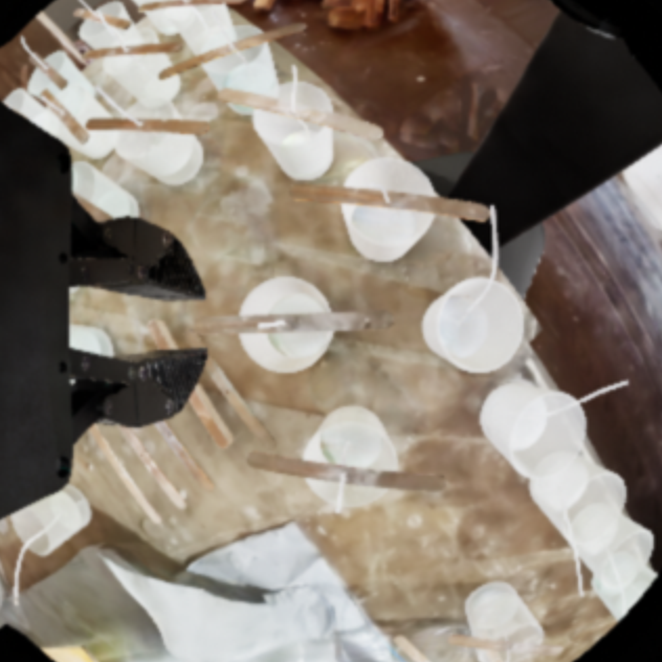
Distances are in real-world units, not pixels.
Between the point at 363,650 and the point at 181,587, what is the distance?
0.603ft

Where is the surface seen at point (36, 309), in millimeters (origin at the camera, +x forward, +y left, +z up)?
(60, 60, 3)

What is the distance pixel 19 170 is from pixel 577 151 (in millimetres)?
441

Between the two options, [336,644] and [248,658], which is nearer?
[248,658]

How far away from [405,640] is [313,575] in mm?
130

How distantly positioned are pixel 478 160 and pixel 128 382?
0.55m

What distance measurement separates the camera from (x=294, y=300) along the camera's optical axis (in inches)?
10.46

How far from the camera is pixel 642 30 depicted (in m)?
0.008

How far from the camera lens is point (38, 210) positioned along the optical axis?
0.06 m

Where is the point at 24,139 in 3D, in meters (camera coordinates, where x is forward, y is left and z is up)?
(0.050, 0.062, 0.038)

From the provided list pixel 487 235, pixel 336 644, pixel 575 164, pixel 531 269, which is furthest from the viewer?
pixel 531 269

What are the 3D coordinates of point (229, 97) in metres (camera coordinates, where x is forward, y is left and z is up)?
(0.215, 0.070, 0.160)

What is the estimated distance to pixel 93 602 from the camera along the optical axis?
0.28m

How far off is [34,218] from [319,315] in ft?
0.54

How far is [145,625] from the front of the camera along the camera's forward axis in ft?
0.85

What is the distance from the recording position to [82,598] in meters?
0.28

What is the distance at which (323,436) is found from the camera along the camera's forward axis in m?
0.27

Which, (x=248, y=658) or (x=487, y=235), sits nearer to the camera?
(x=248, y=658)

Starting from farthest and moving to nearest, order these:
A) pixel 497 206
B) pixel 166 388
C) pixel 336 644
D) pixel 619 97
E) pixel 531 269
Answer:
pixel 531 269
pixel 497 206
pixel 336 644
pixel 619 97
pixel 166 388

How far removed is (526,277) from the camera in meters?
0.88

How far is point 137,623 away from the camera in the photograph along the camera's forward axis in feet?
0.86

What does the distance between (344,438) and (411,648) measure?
9.97 inches
